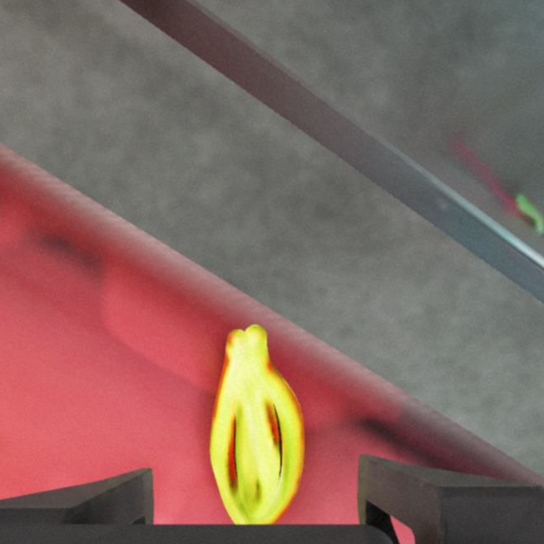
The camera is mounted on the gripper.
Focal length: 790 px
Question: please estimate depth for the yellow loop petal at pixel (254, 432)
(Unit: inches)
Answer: about 9.0 inches

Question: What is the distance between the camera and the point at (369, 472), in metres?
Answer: about 0.182 metres

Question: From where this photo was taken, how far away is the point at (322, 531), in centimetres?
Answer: about 12.1 centimetres

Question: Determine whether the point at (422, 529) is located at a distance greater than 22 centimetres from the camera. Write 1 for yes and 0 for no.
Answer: 0

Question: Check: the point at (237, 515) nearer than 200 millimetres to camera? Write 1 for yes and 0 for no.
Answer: 0

